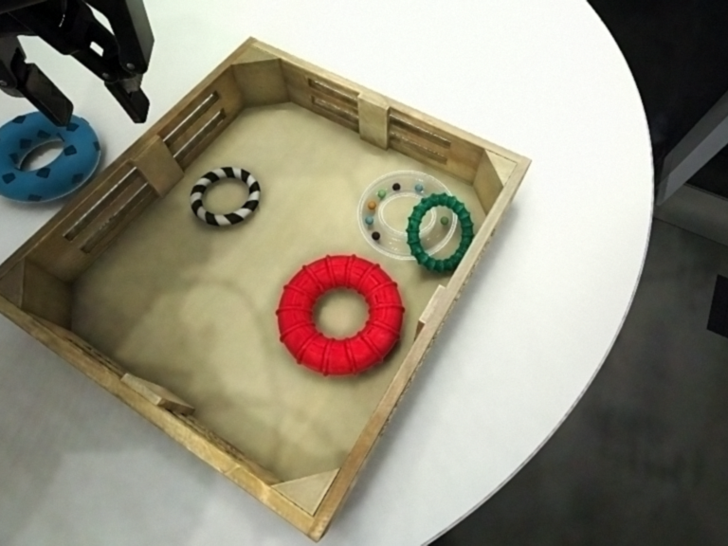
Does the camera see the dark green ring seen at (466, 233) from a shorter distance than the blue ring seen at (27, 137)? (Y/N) Y.
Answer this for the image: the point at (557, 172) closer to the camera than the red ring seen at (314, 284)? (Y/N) N.
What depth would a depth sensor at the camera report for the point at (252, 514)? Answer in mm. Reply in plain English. It's about 283 mm away.
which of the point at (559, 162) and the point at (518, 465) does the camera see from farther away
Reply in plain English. It's the point at (559, 162).
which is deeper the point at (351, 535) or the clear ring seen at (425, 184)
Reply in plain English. Looks like the clear ring seen at (425, 184).
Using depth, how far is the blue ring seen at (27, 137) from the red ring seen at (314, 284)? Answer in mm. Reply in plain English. Around 312 mm, point to point.
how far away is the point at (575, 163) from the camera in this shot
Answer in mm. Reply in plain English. It's roughly 394 mm from the lens.
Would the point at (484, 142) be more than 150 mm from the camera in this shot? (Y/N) Y.
